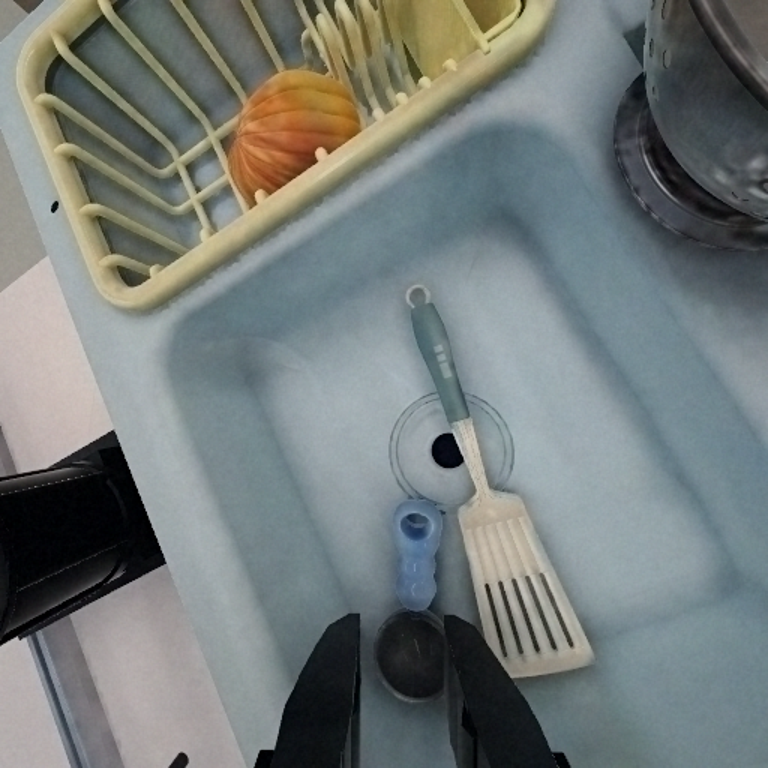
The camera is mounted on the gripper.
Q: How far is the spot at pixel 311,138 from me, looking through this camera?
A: 11.3 centimetres
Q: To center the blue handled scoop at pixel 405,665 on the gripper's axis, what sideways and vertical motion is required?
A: 0.4 centimetres to the right, then 4.9 centimetres down
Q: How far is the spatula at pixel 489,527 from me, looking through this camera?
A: 15.4 centimetres
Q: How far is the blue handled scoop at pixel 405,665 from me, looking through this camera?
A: 15.5 centimetres
